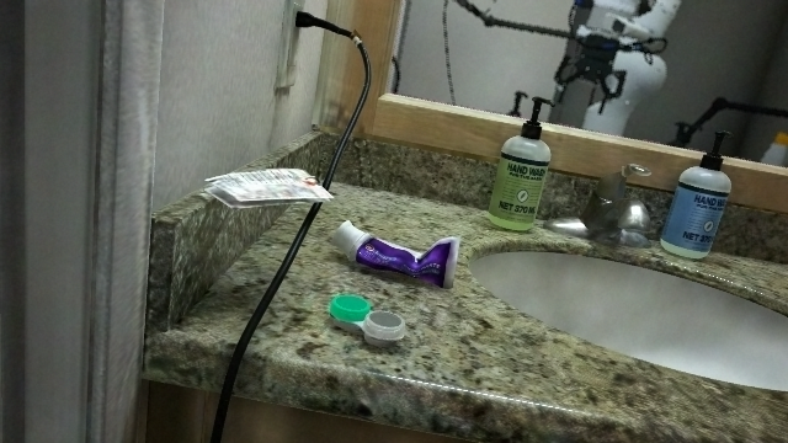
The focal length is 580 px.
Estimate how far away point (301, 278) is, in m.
0.52
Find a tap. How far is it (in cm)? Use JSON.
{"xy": [616, 219], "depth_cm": 79.9}
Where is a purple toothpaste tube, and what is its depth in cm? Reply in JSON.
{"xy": [382, 251], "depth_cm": 57.6}
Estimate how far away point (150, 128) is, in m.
0.34
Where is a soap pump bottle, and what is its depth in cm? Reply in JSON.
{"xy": [516, 196], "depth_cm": 79.3}
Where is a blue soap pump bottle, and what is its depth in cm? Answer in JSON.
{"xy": [693, 203], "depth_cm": 81.2}
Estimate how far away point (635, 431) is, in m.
0.38
